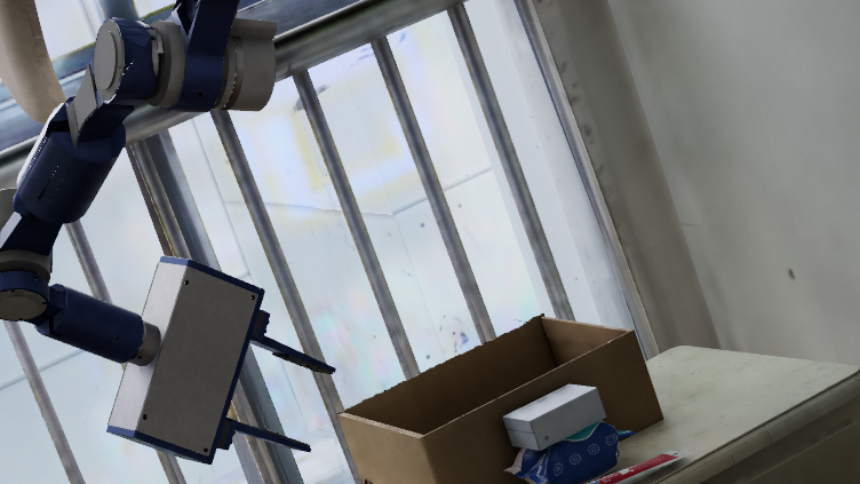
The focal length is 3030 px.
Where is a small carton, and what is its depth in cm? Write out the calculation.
Pixel: (552, 417)
Opposite edges: (510, 439), (599, 394)
Apparent span = sqrt((599 - 510)**2 + (439 - 394)**2) = 100 px
Real span ~ 10.4 cm
Distance from the camera = focal length * real span / apparent span = 3030 * 10.4 / 100 = 315.1 cm
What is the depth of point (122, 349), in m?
2.457
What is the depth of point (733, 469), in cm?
312.1
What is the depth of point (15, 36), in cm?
289.8
